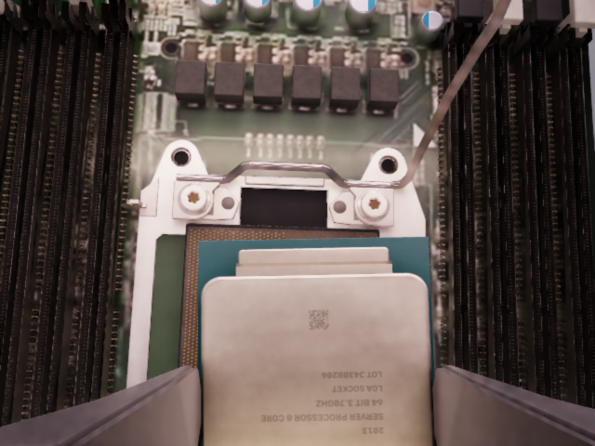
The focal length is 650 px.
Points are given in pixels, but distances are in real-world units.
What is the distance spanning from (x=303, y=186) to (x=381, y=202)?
0.070 ft

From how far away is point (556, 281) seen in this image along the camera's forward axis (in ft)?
0.566

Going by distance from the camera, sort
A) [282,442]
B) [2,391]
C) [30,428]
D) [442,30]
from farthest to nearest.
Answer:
[442,30], [2,391], [282,442], [30,428]

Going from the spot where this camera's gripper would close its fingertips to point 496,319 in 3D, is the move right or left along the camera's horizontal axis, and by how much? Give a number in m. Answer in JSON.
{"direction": "right", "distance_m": 0.049}

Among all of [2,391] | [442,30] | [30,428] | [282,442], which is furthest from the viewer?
[442,30]

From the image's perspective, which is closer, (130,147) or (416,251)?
(416,251)

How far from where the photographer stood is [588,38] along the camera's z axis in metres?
0.175

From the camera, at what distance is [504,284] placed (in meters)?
0.168

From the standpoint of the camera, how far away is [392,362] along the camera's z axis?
0.119 metres

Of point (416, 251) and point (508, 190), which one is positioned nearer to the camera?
point (416, 251)

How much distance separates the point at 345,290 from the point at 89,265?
0.075m

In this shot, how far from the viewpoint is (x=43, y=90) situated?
0.173 meters

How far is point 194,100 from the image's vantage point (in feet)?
0.582

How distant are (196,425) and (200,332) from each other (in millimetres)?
17

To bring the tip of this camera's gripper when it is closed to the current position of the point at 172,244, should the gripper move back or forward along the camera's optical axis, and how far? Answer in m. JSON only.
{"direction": "forward", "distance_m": 0.050}

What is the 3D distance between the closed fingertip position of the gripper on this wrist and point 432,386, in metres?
0.023

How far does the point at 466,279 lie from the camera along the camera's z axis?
0.547 feet

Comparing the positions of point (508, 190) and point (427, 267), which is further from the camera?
point (508, 190)

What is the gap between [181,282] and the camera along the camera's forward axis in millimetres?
169

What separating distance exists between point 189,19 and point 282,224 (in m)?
0.065

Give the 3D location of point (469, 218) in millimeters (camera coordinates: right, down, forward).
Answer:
(46, -1, 171)

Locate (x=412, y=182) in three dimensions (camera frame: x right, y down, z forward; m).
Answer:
(0.031, -0.011, 0.175)

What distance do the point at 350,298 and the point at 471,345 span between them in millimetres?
56

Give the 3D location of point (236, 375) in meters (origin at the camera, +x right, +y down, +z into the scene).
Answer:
(-0.011, 0.028, 0.119)

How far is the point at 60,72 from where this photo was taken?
0.585 ft

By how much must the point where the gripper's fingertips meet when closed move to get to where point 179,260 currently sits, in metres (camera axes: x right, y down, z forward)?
(-0.033, -0.020, 0.049)
